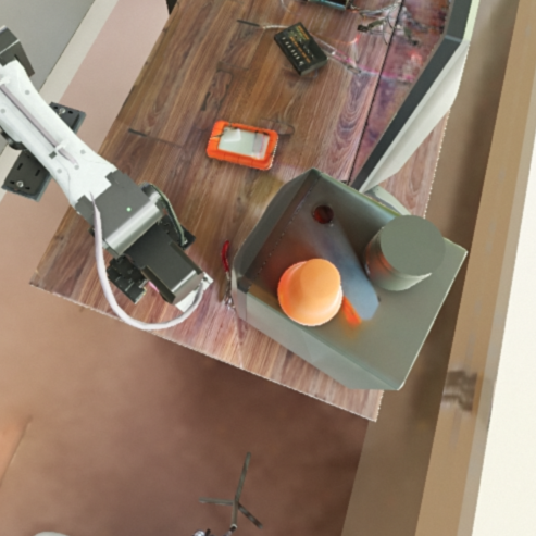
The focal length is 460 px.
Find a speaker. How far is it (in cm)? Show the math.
Pixel: (390, 337)
Opposite edges: (249, 233), (429, 330)
Span in the image = √((429 - 249)² + (330 - 233)²) = 204 px
True span ≈ 23.7 cm
Depth = focal length · true span / span in the image = 460 · 23.7 / 204 = 53.4 cm
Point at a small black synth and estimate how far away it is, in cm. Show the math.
Pixel: (296, 39)
Opposite edges: (288, 58), (314, 39)
Span in the image = √((314 - 288)² + (58 - 39)²) = 32 px
True span ≈ 7.1 cm
Depth = focal length · true span / span in the image = 460 · 7.1 / 32 = 102.1 cm
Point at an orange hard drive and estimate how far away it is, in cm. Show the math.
Pixel: (238, 150)
Opposite edges: (211, 137), (274, 151)
Span in the image = √((274 - 211)² + (151 - 137)²) = 65 px
True span ≈ 12.9 cm
Depth = focal length · true span / span in the image = 460 · 12.9 / 65 = 91.3 cm
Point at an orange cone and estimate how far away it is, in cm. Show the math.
Pixel: (313, 277)
Opposite edges: (278, 291), (341, 291)
Span in the image = 341 - 278 = 63 px
True span ≈ 7.1 cm
Depth = focal length · true span / span in the image = 460 · 7.1 / 63 = 51.8 cm
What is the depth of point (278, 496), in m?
1.37
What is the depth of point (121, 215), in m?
0.51
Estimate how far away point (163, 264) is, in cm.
54.6
